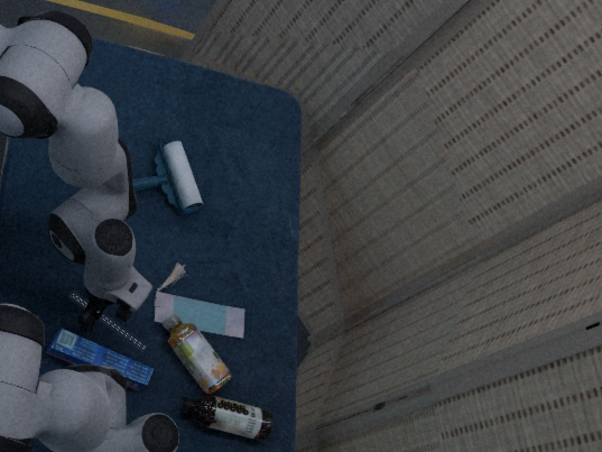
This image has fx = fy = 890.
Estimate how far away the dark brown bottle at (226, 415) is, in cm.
187.7
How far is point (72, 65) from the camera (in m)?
1.329
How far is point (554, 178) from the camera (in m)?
1.908
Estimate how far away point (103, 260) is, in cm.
158.3
